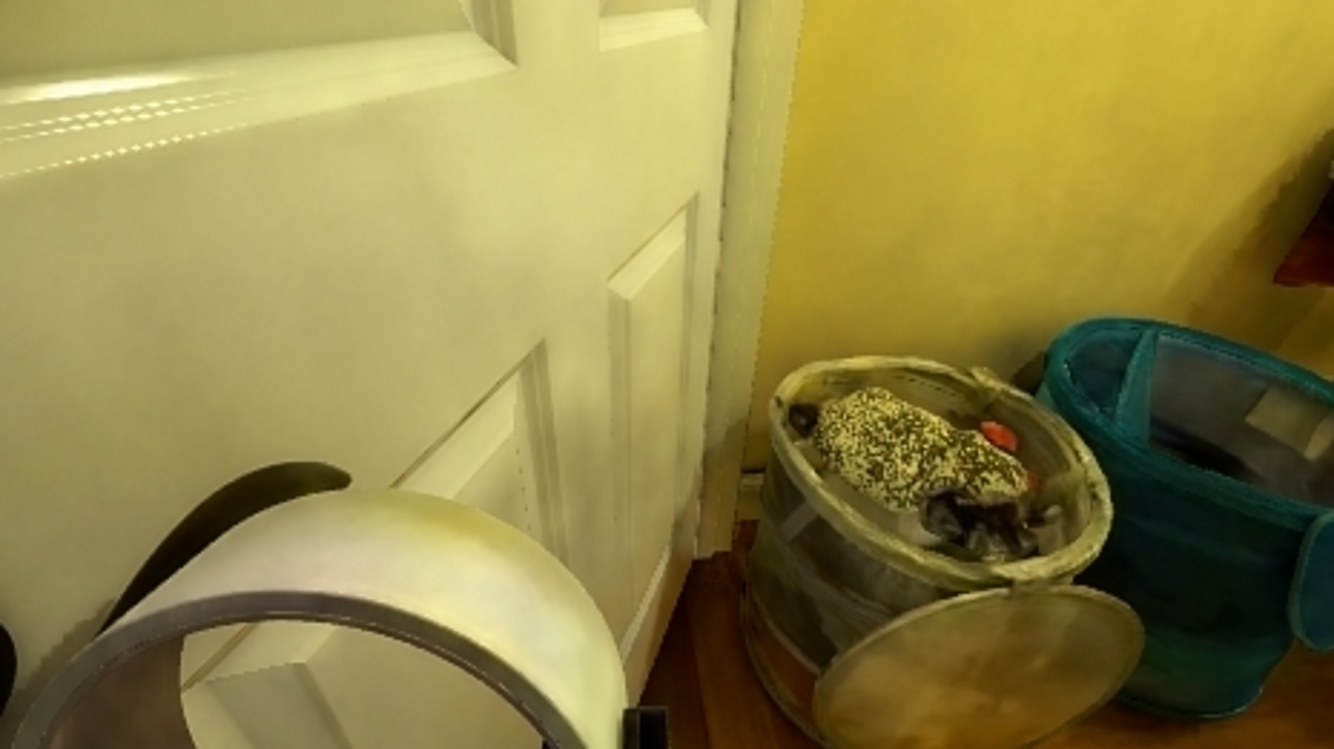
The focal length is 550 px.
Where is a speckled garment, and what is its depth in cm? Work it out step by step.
Pixel: (896, 457)
Edge pixels: (881, 504), (925, 410)
Size in the image = √((925 - 881)² + (504 - 410)²) = 104 px
Actual size ≈ 16.6 cm
Distance from the camera = focal length · actual size / size in the image = 550 · 16.6 / 104 = 87.8 cm
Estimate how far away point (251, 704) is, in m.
0.231
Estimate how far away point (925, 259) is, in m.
0.961
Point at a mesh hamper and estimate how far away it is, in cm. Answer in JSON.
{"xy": [991, 675], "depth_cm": 68.7}
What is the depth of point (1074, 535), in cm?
75.4
